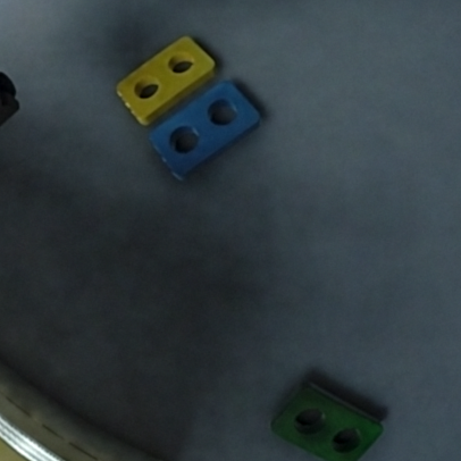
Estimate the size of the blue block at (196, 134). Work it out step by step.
Actual size ≈ 4.4 cm
Edge pixels: (163, 159), (247, 98)
Size in the image = √((247 - 163)² + (159 - 98)²) = 104 px
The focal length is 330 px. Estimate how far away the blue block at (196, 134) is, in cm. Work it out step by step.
Depth = focal length · actual size / size in the image = 330 · 4.4 / 104 = 14.0 cm
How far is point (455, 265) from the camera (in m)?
0.12
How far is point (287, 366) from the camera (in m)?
0.12
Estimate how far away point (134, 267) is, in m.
0.14
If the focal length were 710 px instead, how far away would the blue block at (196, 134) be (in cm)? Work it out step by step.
Depth = focal length · actual size / size in the image = 710 · 4.4 / 104 = 30.0 cm
